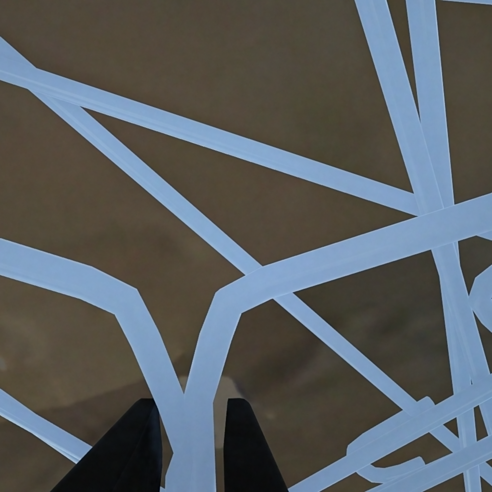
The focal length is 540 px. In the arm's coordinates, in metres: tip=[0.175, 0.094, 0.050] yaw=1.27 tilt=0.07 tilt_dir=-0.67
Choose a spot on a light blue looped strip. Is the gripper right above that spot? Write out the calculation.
Light blue looped strip: at (359, 458)
Spot straight below the gripper: (216, 264)
Offset right in the picture ≈ 0.038 m
Offset up in the picture ≈ -0.047 m
Picture right, in the arm's axes = (cos(yaw), sin(yaw)) = (cos(1.27), sin(1.27)) = (0.296, 0.955)
Picture up, in the arm's axes = (-sin(yaw), cos(yaw)) = (-0.955, 0.296)
Move = offset right * picture right + offset up * picture up = 0.038 * (0.296, 0.955) + (-0.047) * (-0.955, 0.296) = (0.056, 0.022) m
New position = tip + move = (0.175, 0.094) + (0.056, 0.022) = (0.231, 0.116) m
Distance to move = sqrt(0.056^2 + 0.022^2) = 0.060 m
Lined up (within 0.02 m)? 0.060 >= 0.02, so no
